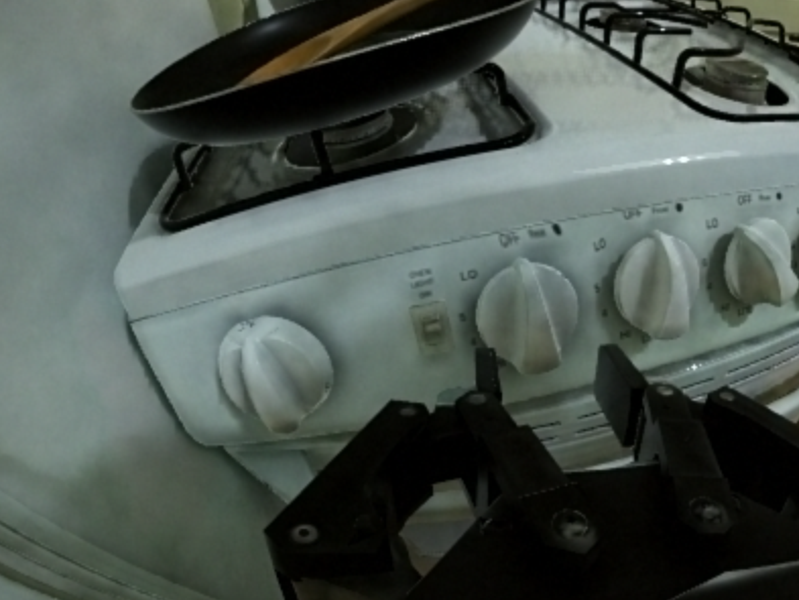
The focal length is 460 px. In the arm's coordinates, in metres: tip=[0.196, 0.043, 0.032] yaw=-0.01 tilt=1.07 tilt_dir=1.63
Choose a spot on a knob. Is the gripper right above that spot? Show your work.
Knob: at (505, 316)
Spot straight below the gripper: (540, 485)
Gap right in the image ≈ -0.012 m
Gap up in the image ≈ 0.046 m
Image right, in the arm's axes = (cos(yaw), sin(yaw)) = (cos(-0.01), sin(-0.01)) = (1.000, -0.010)
Image up, in the arm's axes = (-sin(yaw), cos(yaw)) = (0.010, 1.000)
Move = gap right × image right + gap up × image up = -0.012 × (1.000, -0.010) + 0.046 × (0.010, 1.000) = (-0.012, 0.046) m
Target = tip + move = (0.196, 0.043) + (-0.012, 0.046) = (0.184, 0.089) m
Length of the move = √((-0.012)² + 0.046²) = 0.048 m
Lined up (within 0.02 m)? 0.048 ≥ 0.02, so no
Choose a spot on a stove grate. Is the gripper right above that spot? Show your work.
Stove grate: at (446, 153)
Spot straight below the gripper: (540, 485)
Gap right in the image ≈ -0.033 m
Gap up in the image ≈ 0.112 m
Image right, in the arm's axes = (cos(yaw), sin(yaw)) = (cos(-0.01), sin(-0.01)) = (1.000, -0.010)
Image up, in the arm's axes = (-sin(yaw), cos(yaw)) = (0.010, 1.000)
Move = gap right × image right + gap up × image up = -0.033 × (1.000, -0.010) + 0.112 × (0.010, 1.000) = (-0.032, 0.112) m
Target = tip + move = (0.196, 0.043) + (-0.032, 0.112) = (0.164, 0.155) m
Length of the move = √((-0.032)² + 0.112²) = 0.116 m
Lined up (within 0.02 m)? 0.116 ≥ 0.02, so no
